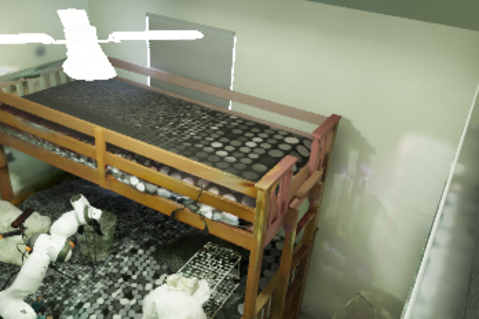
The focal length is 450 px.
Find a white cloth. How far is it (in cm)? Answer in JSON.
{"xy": [181, 314], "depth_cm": 226.4}
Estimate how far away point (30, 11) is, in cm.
317.8
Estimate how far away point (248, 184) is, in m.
2.154
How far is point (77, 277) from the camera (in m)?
2.923
